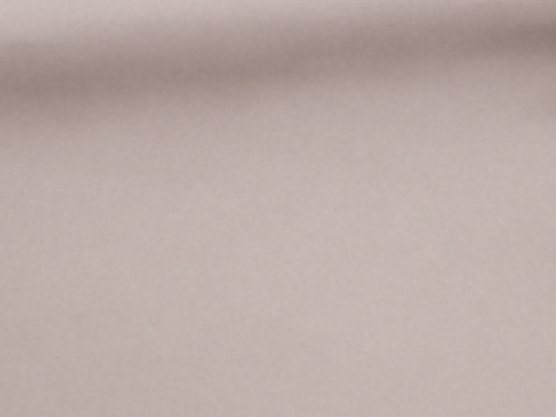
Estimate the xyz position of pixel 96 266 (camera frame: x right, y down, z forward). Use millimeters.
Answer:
(-30, 9, 224)

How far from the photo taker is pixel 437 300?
0.202 metres

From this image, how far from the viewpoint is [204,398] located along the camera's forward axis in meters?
0.182

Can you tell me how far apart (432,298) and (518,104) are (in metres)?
0.095

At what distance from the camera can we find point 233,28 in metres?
0.360

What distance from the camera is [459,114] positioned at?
11.10 inches

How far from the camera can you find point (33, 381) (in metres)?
0.190

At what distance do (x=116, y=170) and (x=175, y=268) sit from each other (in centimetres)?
5.0

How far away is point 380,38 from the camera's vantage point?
0.342 meters

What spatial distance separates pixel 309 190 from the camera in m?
0.248

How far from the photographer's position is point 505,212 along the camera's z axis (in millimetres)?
231

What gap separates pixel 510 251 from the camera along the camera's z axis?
216mm

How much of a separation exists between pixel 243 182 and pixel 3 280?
2.06 inches

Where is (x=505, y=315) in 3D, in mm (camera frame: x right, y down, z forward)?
(34, 16, 196)

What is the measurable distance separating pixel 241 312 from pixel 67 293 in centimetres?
3.0

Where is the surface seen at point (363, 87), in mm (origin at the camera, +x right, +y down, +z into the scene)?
(20, -28, 304)
